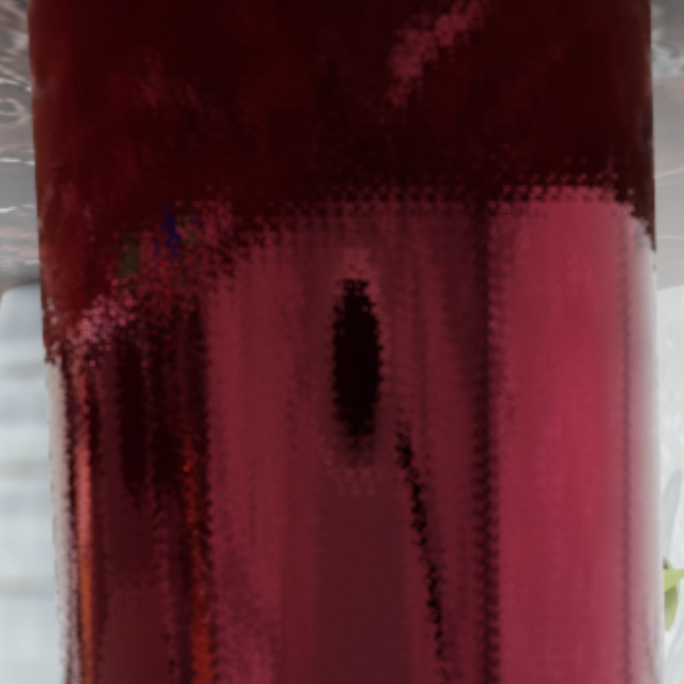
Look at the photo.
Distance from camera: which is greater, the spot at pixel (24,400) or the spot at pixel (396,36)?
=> The spot at pixel (24,400)
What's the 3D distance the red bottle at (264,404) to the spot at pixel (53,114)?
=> 2.7cm
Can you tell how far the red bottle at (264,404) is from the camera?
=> 6.0cm
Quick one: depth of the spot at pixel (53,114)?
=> 7.0cm
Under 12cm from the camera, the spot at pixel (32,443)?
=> No
